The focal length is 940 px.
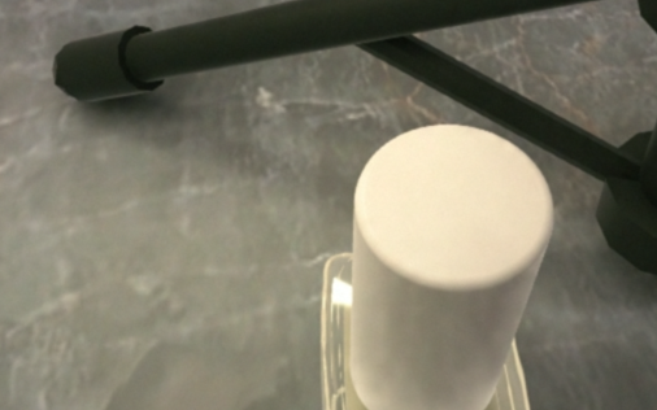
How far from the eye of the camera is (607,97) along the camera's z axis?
16.8 centimetres

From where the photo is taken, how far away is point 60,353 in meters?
0.14

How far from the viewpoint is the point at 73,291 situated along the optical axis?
0.15 m

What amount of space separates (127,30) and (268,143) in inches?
1.18

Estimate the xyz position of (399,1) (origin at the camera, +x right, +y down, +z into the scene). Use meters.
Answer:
(0.009, -0.026, 0.122)

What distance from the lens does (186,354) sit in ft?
0.45

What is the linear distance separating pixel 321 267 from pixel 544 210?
0.256 feet

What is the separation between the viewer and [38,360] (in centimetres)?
13.8

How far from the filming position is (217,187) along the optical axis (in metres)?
0.16

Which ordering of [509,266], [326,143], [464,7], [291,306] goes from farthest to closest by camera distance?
[326,143], [291,306], [464,7], [509,266]

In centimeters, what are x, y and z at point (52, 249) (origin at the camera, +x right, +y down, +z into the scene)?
(-4.4, 0.7, 15.1)

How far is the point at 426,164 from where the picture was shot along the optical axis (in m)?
0.07

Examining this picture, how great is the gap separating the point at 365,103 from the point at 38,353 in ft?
0.23

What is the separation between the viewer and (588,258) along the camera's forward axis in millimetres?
146

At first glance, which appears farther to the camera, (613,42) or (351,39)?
(613,42)

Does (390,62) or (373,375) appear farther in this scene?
(390,62)

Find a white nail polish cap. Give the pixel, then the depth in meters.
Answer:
[431,218], 0.071 meters

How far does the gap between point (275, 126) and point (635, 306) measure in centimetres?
6.8
